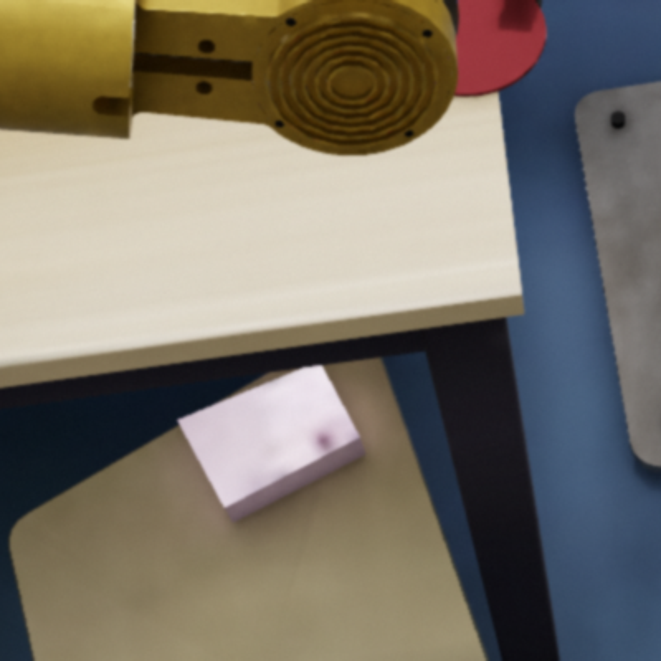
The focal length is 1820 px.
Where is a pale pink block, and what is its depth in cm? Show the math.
Position in the image: (248, 430)
Endpoints: (204, 471), (341, 401)
Size in the image = sqrt((341 - 204)^2 + (471 - 401)^2) = 154 px
Real size: about 11.2 cm
Depth = focal length * real size / size in the image = 1820 * 11.2 / 154 = 132.4 cm
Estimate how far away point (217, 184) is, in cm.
110.4
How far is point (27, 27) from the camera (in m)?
0.590
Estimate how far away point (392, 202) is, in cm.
108.3
